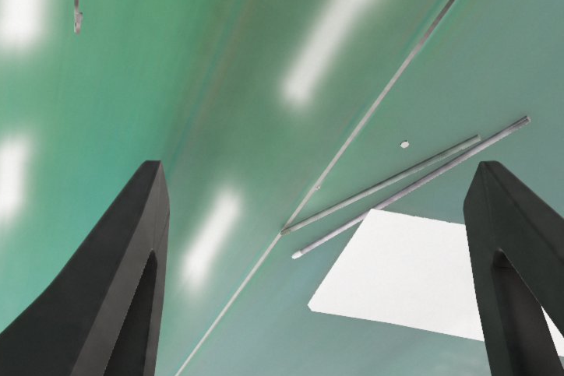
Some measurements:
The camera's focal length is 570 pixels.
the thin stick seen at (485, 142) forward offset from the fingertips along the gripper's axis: 94 mm
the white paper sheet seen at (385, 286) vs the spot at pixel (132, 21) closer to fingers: the spot at pixel (132, 21)
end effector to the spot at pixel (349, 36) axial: 103 mm
